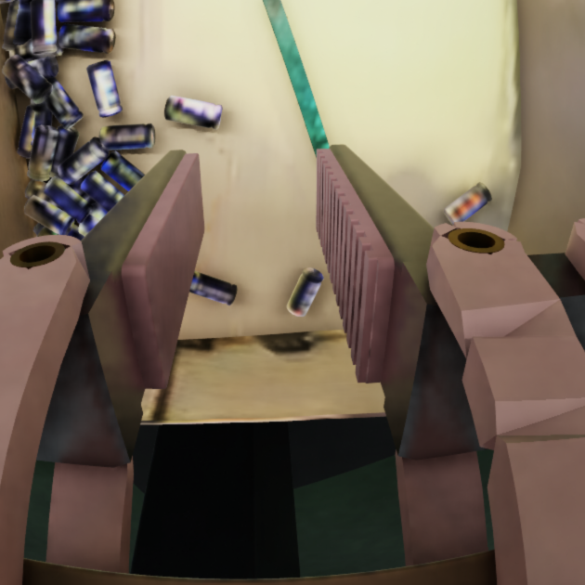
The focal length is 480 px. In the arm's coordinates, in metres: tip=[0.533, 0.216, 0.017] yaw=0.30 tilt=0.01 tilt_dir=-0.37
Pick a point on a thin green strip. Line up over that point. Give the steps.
Thin green strip: pixel (292, 71)
Spot straight below the gripper: (257, 138)
Error right in the image ≈ 0.012 m
Error up in the image ≈ 0.023 m
Image right, in the arm's axes = (cos(yaw), sin(yaw)) = (cos(0.30), sin(0.30)) = (0.955, 0.296)
Image up, in the arm's axes = (-sin(yaw), cos(yaw)) = (-0.296, 0.955)
Move = error right * image right + error up * image up = 0.012 * (0.955, 0.296) + 0.023 * (-0.296, 0.955) = (0.005, 0.026) m
Target = tip + move = (0.533, 0.216) + (0.005, 0.026) = (0.538, 0.242) m
Length of the move = sqrt(0.005^2 + 0.026^2) = 0.026 m
Lined up before the move (within 0.02 m)? 0.026 >= 0.02, so no
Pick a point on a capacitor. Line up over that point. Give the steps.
Capacitor: pixel (191, 110)
Spot straight below the gripper: (257, 138)
Error right in the image ≈ -0.020 m
Error up in the image ≈ 0.013 m
Image right, in the arm's axes = (cos(yaw), sin(yaw)) = (cos(0.30), sin(0.30)) = (0.955, 0.296)
Image up, in the arm's axes = (-sin(yaw), cos(yaw)) = (-0.296, 0.955)
Move = error right * image right + error up * image up = -0.020 * (0.955, 0.296) + 0.013 * (-0.296, 0.955) = (-0.023, 0.006) m
Target = tip + move = (0.533, 0.216) + (-0.023, 0.006) = (0.510, 0.222) m
Length of the move = sqrt((-0.023)^2 + 0.006^2) = 0.024 m
Lined up before the move (within 0.02 m)? 0.024 >= 0.02, so no
